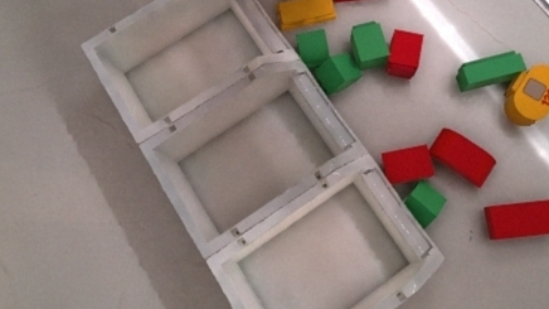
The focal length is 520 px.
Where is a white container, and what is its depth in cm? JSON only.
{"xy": [239, 183], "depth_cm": 54.9}
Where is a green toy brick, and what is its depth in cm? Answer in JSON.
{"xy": [375, 48], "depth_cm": 55.8}
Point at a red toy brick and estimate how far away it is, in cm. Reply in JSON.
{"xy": [404, 172], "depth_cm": 52.6}
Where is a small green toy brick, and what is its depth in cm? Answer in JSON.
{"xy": [431, 203], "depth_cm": 51.2}
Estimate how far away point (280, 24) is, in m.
0.606
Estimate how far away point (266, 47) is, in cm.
55.9
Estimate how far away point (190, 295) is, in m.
0.520
